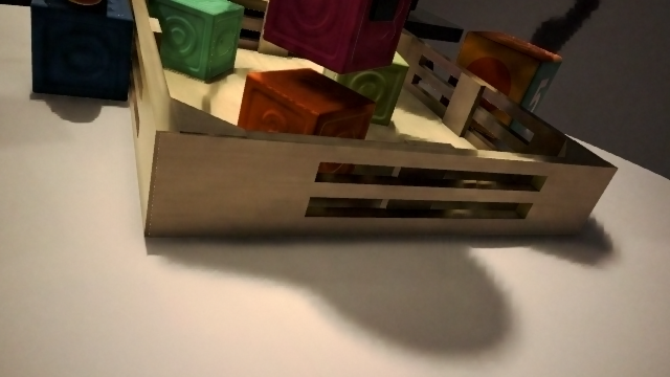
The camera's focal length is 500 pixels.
Q1. i need the depth for the point at (648, 223)
(in centimetres) Roughly is fine. Return JSON.
A1. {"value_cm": 40}

Q2. How far from the camera would you say the point at (206, 218) is? (in centimetres) Roughly is fine. Return JSON.
A2. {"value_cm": 23}

Q3. Give me the depth of the point at (629, 85). (in centimetres) Roughly is fine. Return JSON.
A3. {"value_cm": 118}

Q4. Can you tell how far the point at (341, 158) is from the camera? (in centimetres) Roughly is fine. Return JSON.
A4. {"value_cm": 24}

Q5. What is the direct line distance between the point at (629, 85) and the point at (75, 303)? (in centimetres) Roughly is fine. Return JSON.
A5. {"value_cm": 130}

Q6. How far from the camera would you say the point at (500, 169) is? (in centimetres) Roughly is fine. Return JSON.
A6. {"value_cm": 28}

Q7. Compute the depth of the point at (75, 303) in camera coordinates. (in centimetres) Roughly is fine. Return JSON.
A7. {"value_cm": 18}

